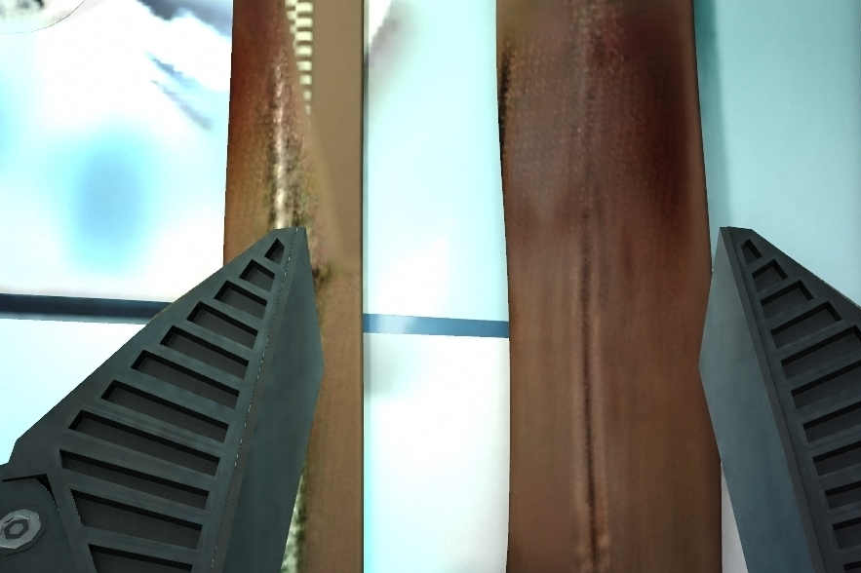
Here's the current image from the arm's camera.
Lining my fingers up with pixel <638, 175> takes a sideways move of 2 cm right.
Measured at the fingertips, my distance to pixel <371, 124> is 5 cm.
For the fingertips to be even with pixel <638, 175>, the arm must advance 4 cm.
